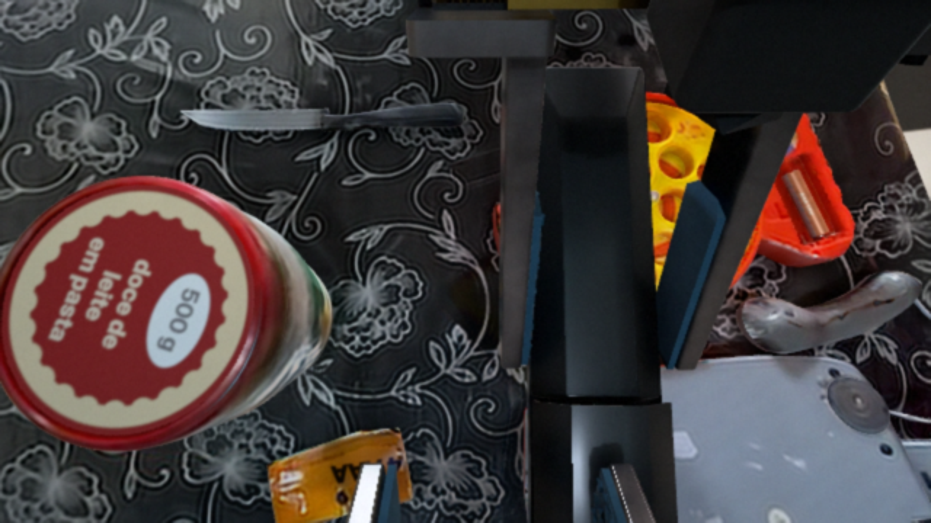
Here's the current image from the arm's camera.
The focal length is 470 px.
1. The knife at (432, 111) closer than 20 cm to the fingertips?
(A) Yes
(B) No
B
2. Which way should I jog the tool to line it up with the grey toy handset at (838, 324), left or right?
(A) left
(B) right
B
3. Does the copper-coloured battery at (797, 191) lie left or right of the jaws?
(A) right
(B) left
A
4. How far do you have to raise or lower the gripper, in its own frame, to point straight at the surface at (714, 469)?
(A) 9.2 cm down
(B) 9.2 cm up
A
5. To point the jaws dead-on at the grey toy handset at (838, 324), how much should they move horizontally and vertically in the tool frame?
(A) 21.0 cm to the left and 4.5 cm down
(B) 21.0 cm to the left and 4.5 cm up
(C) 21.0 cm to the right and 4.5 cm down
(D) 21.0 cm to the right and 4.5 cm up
C
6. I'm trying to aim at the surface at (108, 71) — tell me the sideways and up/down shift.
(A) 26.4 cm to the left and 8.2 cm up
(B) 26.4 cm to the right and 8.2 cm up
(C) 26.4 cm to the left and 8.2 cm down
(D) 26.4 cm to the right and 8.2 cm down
A
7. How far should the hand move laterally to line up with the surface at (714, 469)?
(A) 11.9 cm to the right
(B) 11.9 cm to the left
A
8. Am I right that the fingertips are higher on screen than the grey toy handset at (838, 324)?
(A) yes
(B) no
B
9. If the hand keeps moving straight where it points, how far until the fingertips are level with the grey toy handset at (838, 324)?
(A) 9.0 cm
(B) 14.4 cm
B
